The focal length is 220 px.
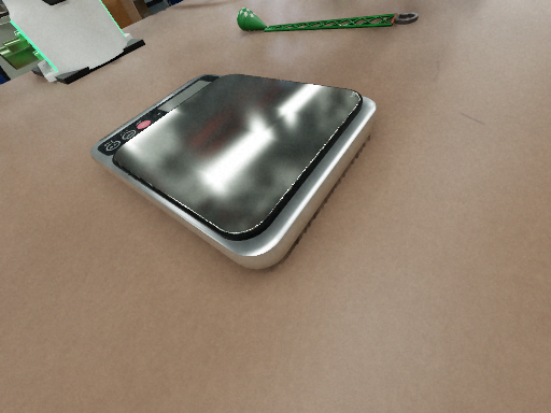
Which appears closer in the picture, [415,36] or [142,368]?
[142,368]

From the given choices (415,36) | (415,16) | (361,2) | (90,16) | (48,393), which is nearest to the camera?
(48,393)

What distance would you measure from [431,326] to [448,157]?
0.341 feet

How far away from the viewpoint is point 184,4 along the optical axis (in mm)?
647

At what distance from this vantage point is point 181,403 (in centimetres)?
8.8

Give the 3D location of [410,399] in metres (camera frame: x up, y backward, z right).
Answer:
(-0.069, -0.077, 0.048)

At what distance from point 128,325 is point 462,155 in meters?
0.215

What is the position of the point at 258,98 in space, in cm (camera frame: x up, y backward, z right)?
(8.6, -17.3, -1.3)

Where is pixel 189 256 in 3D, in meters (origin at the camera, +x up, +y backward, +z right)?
(-0.030, -0.129, -0.051)

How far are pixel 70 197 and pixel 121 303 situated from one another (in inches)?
5.03

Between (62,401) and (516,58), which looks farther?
(516,58)

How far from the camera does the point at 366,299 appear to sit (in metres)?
0.098

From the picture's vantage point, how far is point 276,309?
10.3cm

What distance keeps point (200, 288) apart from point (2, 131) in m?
0.422

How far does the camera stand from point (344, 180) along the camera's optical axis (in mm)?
141

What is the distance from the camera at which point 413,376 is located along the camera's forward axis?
0.080 metres

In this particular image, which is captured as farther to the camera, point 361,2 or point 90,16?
point 90,16

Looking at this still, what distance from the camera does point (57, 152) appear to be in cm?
23.9

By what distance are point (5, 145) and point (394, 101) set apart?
0.452 meters

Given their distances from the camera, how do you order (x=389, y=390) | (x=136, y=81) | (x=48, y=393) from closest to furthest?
1. (x=389, y=390)
2. (x=48, y=393)
3. (x=136, y=81)

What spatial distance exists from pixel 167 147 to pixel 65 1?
433 millimetres

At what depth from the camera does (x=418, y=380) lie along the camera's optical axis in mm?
80

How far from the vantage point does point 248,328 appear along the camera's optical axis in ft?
0.329
